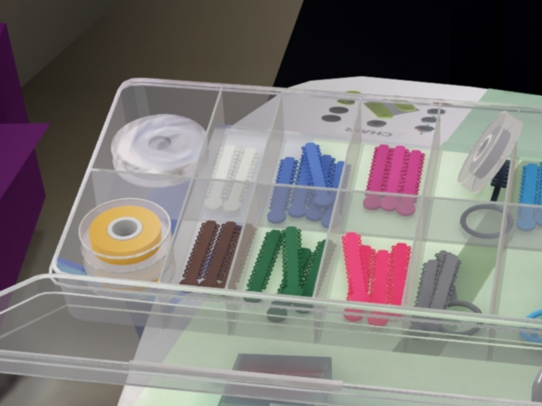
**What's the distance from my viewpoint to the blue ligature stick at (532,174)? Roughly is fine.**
That's 38 inches.

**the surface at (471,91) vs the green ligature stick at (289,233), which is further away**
The surface at (471,91) is deeper.

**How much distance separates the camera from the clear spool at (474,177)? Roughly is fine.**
I'd estimate 37 inches.

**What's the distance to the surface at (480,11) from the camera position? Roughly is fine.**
I'd estimate 72 inches.

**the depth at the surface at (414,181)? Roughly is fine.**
That's 38 inches.

